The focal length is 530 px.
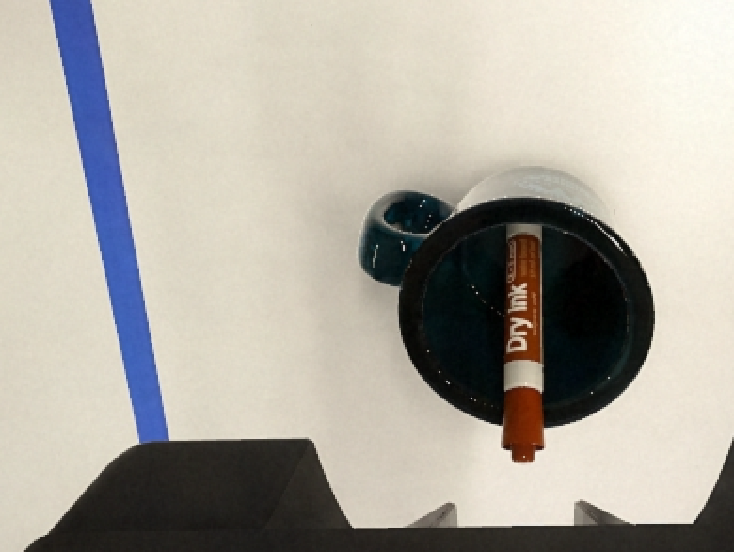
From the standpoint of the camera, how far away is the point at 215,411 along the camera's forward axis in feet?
1.336

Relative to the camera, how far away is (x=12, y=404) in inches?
18.26

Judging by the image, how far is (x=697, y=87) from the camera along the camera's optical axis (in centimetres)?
22.5

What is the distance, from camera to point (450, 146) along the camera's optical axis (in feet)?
0.916

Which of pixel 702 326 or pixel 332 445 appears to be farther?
pixel 332 445

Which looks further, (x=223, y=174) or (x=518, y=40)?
(x=223, y=174)

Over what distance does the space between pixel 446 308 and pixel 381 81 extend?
0.402 ft

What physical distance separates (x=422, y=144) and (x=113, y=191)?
191mm

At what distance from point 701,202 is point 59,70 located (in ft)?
1.171

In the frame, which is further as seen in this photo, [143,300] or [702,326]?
[143,300]

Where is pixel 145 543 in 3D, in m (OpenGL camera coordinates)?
(-0.016, -0.021, -0.048)

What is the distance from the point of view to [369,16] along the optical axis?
0.881 feet

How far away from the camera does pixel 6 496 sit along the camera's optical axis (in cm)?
51.1

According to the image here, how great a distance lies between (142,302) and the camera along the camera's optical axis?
0.388m

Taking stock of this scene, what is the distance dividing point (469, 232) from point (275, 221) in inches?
6.33

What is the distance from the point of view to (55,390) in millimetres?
445

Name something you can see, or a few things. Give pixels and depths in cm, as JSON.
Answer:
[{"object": "orange marker", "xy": [526, 349], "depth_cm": 21.8}]

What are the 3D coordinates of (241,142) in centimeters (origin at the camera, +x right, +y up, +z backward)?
(-6.3, 7.6, -31.9)
